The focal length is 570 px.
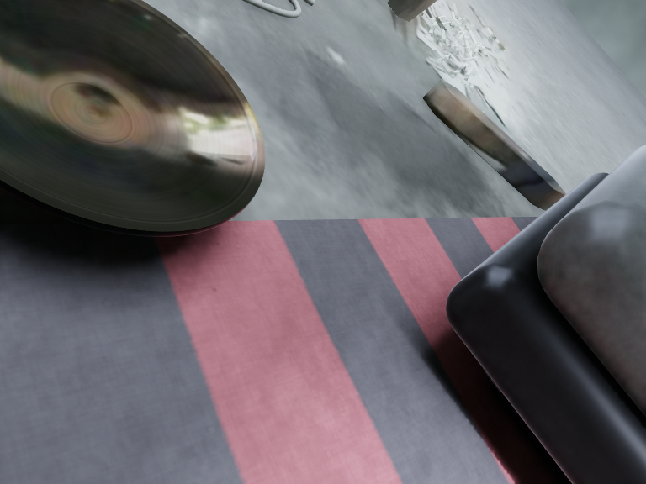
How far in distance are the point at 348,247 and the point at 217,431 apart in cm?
21.7

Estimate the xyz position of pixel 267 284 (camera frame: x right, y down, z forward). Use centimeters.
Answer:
(-3.9, 3.0, 40.0)

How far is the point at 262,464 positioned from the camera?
0.32 m

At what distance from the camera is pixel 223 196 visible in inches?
13.69

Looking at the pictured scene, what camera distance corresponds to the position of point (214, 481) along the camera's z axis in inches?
11.52

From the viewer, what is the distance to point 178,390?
31.1cm

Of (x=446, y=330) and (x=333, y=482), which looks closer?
(x=333, y=482)

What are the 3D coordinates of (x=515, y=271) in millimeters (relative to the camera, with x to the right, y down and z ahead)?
(132, 21, 394)

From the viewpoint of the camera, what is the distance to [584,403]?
1.223ft

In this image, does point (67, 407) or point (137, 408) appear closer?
point (67, 407)

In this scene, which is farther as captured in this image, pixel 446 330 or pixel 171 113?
pixel 446 330

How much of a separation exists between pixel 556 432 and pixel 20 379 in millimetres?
328

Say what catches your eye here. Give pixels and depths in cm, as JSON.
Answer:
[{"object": "brown bar", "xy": [446, 107], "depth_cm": 80.2}]

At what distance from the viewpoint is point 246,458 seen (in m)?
0.31

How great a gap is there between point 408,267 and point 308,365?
0.18 meters

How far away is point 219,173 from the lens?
0.37 m

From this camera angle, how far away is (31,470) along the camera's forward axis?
24.5 centimetres

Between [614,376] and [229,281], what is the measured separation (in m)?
0.26
